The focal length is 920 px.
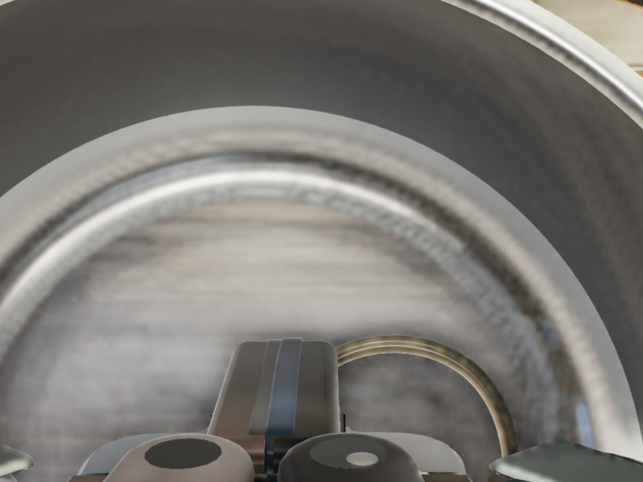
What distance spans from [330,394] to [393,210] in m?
0.053

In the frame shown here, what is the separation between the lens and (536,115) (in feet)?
0.343

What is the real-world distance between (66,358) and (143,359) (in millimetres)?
12

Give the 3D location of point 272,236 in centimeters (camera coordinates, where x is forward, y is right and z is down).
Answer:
(14.7, -0.8, -0.1)

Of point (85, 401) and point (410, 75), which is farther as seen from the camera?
point (85, 401)

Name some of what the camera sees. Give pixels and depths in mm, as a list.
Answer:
- metal ring [505,441]: 122 mm

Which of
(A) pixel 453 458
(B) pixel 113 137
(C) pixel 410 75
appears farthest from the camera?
(B) pixel 113 137

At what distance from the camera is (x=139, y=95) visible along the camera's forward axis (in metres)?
0.124

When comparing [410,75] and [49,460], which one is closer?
[410,75]

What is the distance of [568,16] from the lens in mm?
126

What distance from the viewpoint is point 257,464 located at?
0.281ft

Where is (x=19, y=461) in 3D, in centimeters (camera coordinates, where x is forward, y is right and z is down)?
(7.4, -2.4, 1.8)

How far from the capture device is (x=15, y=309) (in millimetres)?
144

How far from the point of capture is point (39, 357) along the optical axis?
0.143 metres

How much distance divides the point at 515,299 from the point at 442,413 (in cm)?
2.1

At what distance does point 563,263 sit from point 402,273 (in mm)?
26

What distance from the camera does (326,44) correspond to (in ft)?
0.363

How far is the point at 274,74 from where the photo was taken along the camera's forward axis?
4.81 inches
